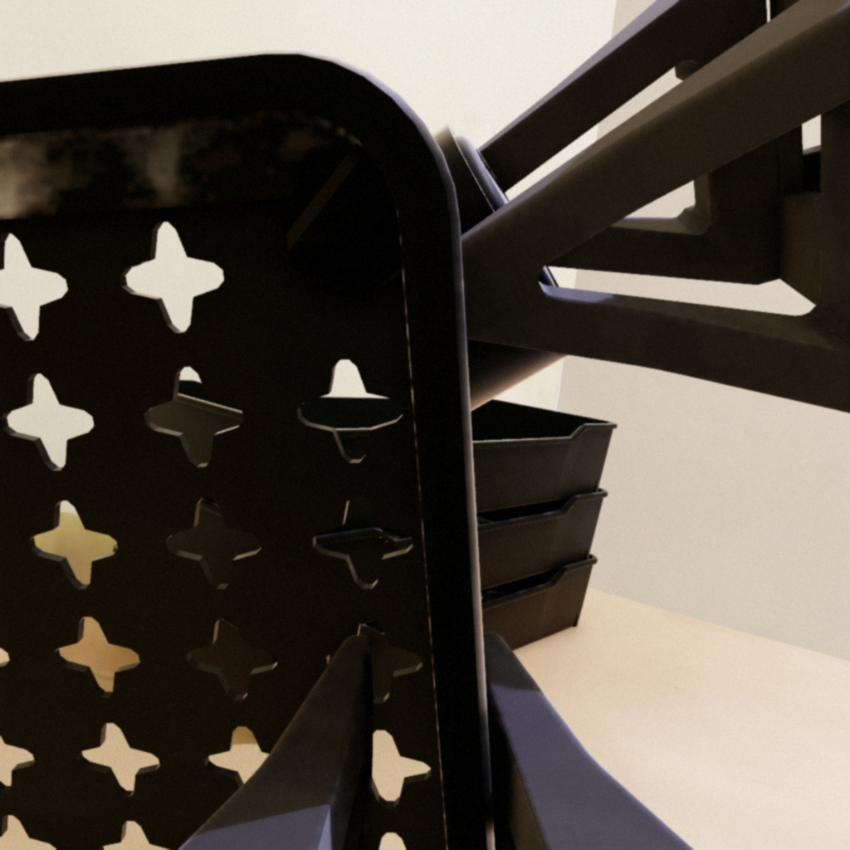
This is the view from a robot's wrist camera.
sideways move to the point at (92, 844): left by 6.5 cm
sideways move to the point at (334, 592): left by 1.4 cm
sideways move to the point at (324, 603): left by 1.6 cm
the point at (334, 592) approach depth from fingertips: 2.1 cm
lens-to-point at (92, 844) distance: 15.0 cm
